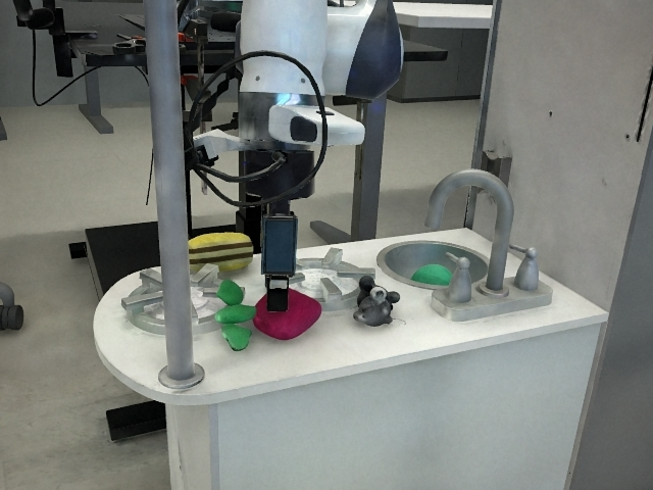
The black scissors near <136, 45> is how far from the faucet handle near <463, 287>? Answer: 563 mm
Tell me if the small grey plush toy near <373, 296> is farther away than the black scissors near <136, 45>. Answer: no
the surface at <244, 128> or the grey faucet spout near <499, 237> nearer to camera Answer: the surface at <244, 128>
